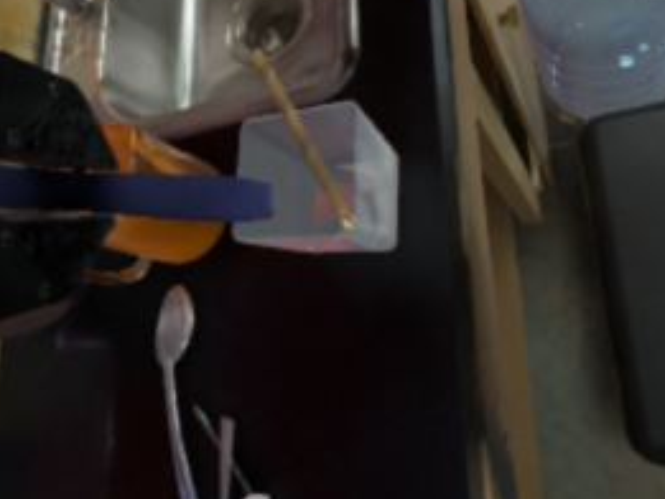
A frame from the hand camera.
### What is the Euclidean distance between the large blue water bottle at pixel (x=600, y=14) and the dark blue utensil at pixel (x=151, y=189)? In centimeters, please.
81.8cm.

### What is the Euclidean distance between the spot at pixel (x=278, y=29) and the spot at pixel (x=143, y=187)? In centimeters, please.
51.2cm.

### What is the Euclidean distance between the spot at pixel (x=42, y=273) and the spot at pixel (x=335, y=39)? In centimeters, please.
30.9cm.

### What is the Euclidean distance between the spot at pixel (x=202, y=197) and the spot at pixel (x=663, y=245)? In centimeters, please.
87.9cm.

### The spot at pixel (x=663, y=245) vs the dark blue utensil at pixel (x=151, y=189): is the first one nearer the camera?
No.

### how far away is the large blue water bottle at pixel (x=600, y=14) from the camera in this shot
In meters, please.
0.797m.

